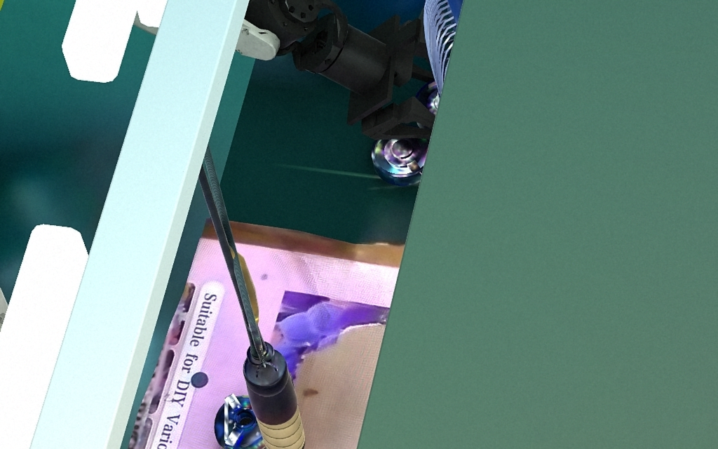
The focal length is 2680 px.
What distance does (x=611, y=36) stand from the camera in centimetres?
184.2

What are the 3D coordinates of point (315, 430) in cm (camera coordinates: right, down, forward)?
(-4.2, 20.1, 262.1)

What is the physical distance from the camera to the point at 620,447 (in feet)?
5.489

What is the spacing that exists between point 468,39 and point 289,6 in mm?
756

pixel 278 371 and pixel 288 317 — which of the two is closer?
pixel 278 371

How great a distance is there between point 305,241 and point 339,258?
0.041m

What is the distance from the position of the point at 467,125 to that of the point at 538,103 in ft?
0.167

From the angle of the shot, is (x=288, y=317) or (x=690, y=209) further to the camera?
(x=288, y=317)

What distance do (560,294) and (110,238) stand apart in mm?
302

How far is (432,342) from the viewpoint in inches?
68.04

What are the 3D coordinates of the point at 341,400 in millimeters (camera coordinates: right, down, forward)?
(-17, 173, 2635)

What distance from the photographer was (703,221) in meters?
1.755

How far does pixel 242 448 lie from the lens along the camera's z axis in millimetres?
2577

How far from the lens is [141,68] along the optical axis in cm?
379.1

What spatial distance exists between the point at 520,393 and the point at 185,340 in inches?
40.46

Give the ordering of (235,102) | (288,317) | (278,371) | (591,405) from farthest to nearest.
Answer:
1. (235,102)
2. (288,317)
3. (278,371)
4. (591,405)

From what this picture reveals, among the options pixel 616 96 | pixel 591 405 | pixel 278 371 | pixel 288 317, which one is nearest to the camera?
pixel 591 405

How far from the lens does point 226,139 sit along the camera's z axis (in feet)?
12.169

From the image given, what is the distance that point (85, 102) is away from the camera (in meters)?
3.769

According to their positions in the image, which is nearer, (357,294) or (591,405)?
(591,405)

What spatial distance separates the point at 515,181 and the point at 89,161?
6.517ft

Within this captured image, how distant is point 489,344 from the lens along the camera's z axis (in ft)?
5.652

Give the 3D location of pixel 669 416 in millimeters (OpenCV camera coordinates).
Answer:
(195, 120, 1681)
